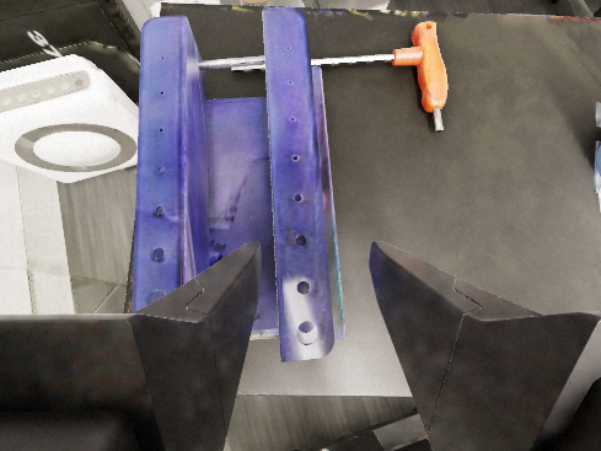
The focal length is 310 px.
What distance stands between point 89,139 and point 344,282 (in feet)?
3.487

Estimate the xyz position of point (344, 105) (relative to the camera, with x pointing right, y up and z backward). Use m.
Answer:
(0.037, 0.100, -0.259)

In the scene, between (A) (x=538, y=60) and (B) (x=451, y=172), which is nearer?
(B) (x=451, y=172)

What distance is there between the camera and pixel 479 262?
23.5 centimetres

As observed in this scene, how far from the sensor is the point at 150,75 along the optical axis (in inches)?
6.64

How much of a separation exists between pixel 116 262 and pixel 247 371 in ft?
3.844

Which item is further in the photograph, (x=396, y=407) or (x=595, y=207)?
(x=396, y=407)

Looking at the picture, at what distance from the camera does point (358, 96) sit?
0.261 meters

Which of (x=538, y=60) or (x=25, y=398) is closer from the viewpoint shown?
(x=25, y=398)

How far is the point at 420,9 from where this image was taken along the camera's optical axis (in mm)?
1454

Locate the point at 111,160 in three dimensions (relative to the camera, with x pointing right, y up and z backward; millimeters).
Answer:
(-703, 242, -1148)

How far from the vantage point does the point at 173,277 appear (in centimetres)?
14.8

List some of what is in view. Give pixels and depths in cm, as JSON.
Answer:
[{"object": "blue channel", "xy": [264, 168], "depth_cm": 24.3}]

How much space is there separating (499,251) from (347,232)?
0.117 metres

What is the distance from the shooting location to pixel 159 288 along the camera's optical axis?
14.7cm

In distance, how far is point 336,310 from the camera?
19.2 cm

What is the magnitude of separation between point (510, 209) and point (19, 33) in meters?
1.304

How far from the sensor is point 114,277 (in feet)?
3.824
